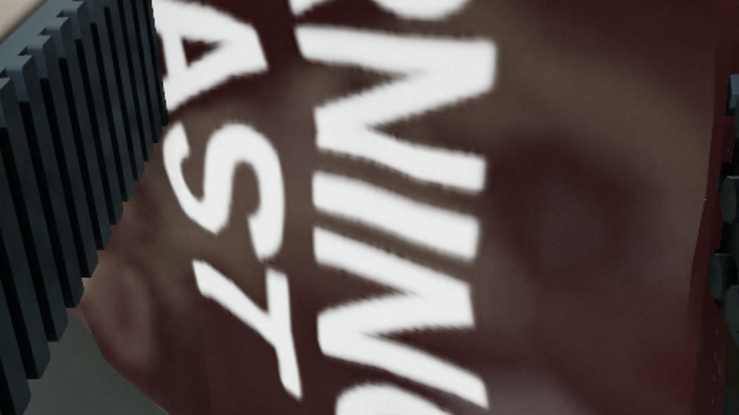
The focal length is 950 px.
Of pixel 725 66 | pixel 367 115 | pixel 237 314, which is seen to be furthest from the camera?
pixel 237 314

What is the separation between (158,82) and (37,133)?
0.113 ft

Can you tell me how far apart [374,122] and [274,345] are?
0.033 meters

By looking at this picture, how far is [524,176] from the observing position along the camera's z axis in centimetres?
7.3

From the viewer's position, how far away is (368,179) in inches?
3.31

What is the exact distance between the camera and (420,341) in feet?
0.283

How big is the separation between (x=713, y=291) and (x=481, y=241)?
0.019 meters

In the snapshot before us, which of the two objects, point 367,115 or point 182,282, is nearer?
point 367,115

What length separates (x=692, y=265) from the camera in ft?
0.221

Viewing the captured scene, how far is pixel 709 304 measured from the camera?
0.070 meters

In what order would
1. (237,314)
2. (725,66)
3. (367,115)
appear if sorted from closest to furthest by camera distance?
(725,66)
(367,115)
(237,314)

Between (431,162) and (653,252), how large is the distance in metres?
0.019

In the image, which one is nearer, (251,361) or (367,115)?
(367,115)

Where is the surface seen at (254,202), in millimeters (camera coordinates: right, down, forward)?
(-12, -1, 97)

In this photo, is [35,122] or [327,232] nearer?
[35,122]

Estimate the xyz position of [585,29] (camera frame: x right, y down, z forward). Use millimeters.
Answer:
(15, -12, 66)

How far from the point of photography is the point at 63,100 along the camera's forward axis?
7.0cm

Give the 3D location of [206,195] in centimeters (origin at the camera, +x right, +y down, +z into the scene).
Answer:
(-1.7, -0.1, 10.2)

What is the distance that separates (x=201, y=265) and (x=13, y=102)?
0.169 feet

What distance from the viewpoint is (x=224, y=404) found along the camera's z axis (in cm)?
11.9

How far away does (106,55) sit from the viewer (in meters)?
0.080

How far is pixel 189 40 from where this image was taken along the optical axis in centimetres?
9.4
